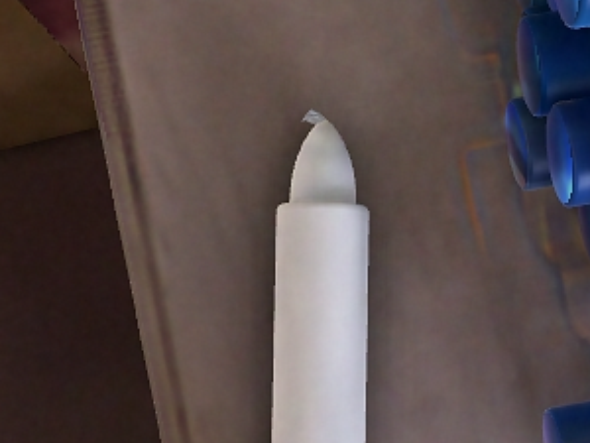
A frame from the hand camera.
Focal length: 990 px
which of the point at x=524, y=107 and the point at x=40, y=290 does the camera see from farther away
point at x=40, y=290
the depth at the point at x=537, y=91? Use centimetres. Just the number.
22.9
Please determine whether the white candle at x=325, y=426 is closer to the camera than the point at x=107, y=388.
yes
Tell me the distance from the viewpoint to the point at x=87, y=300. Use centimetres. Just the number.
101.3
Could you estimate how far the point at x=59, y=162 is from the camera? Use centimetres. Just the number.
103.3
